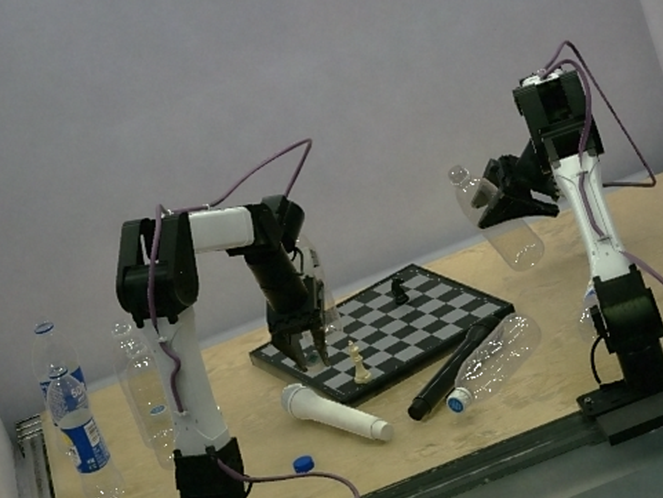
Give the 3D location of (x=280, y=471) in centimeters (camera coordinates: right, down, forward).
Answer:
(-7.3, 31.7, 369.7)

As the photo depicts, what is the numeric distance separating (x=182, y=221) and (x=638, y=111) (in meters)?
1.113

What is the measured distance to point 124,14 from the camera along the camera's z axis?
13.242 feet

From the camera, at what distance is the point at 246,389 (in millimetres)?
3989

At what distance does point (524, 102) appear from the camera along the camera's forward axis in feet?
11.805

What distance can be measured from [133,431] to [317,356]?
400 mm

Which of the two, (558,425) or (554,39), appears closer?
(558,425)

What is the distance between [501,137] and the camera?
4210 millimetres

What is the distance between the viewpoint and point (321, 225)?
4208 mm

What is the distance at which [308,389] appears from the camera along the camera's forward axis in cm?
380.9

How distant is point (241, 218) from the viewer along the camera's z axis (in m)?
3.550

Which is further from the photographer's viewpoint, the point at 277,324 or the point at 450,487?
the point at 277,324

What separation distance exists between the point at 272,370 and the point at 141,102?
47.7cm

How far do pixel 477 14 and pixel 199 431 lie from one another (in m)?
1.031

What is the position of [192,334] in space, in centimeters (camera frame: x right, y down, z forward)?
(-18.4, 11.3, 341.1)

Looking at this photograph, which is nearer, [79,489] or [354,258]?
[79,489]

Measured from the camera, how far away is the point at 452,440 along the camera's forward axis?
360.5cm

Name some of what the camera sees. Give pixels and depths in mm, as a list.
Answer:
- white microphone [368, 425]: 3671 mm
- clear bottle [97, 457]: 3736 mm
